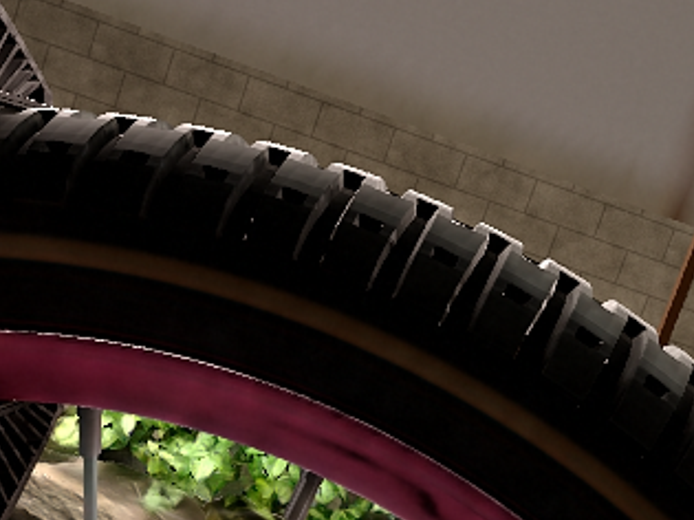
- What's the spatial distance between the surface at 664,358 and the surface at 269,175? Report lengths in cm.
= 7.4
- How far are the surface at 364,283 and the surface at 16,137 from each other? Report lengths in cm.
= 6.6
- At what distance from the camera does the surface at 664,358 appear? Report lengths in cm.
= 15.1
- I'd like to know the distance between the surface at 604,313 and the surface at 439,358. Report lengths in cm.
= 3.0
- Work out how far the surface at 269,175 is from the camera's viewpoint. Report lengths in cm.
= 16.2
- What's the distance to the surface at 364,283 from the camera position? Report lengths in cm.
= 14.6
